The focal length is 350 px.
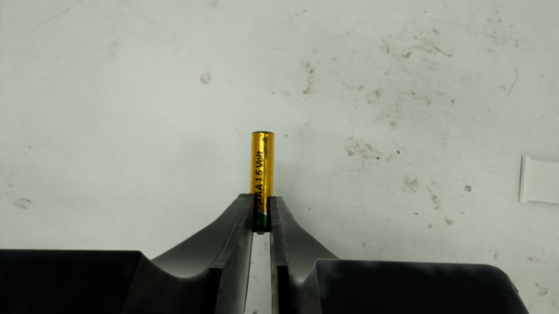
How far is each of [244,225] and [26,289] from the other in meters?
0.080

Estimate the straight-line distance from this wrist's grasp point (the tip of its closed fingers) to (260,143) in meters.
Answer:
0.021

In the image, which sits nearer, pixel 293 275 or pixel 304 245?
pixel 293 275

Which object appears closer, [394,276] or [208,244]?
[394,276]

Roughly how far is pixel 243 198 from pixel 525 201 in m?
0.169

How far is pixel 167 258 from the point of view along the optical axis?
80 mm

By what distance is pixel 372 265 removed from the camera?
3.5 cm

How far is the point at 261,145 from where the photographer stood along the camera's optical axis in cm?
14.8

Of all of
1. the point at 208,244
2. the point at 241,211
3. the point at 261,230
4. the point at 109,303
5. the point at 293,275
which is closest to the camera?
the point at 109,303

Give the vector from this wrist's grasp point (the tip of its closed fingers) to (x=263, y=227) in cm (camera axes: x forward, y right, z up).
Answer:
(0.0, 0.1, -1.4)

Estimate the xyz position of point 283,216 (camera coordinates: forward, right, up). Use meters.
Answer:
(0.117, 0.001, -0.020)

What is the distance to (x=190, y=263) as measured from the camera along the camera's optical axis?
0.076 meters

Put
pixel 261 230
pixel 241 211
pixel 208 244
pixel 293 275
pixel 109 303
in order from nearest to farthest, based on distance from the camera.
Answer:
pixel 109 303 → pixel 293 275 → pixel 208 244 → pixel 241 211 → pixel 261 230

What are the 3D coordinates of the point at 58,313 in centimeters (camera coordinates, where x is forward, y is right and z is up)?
(3.2, -2.0, -1.4)

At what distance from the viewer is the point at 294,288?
0.061 meters

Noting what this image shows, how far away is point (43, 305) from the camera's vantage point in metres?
0.032

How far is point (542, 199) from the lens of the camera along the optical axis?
202 millimetres

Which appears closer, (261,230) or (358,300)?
(358,300)

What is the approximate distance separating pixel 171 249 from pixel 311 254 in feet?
0.113

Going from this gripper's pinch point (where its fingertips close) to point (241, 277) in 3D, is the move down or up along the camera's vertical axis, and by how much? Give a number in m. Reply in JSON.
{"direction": "down", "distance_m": 0.023}

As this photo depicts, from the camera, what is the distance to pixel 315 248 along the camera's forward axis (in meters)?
0.090

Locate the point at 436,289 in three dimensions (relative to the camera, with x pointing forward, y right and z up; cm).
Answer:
(3.4, 1.5, -1.3)

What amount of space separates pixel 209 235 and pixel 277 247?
0.064 ft

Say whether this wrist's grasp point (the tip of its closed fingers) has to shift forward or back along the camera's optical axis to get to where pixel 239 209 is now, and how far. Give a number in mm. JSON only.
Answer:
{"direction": "back", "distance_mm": 21}

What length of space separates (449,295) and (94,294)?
34 millimetres

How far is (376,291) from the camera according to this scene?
34 mm
